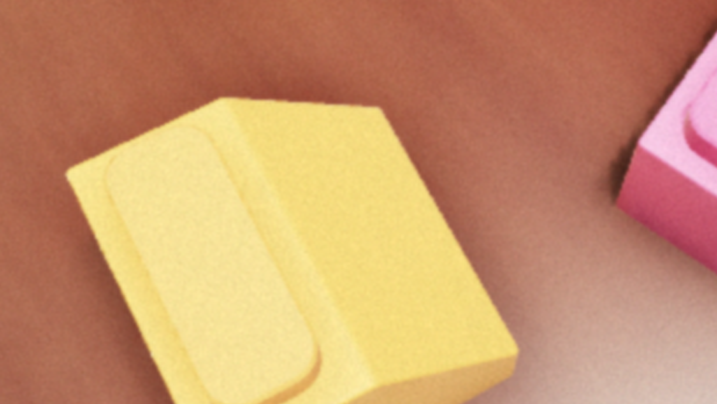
From the camera's viewpoint, the farther of point <660, 33> and point <286, 128> is point <660, 33>.
Between the yellow sloped brick seen at <302, 358> and point <158, 103>, the one closer to the camera is the yellow sloped brick seen at <302, 358>.
distance from point <158, 103> to the yellow sloped brick seen at <302, 358> is roughly 2 in
The z-distance from the camera to point <497, 19> is 7 in.
The depth of point <5, 207> is 6 in.
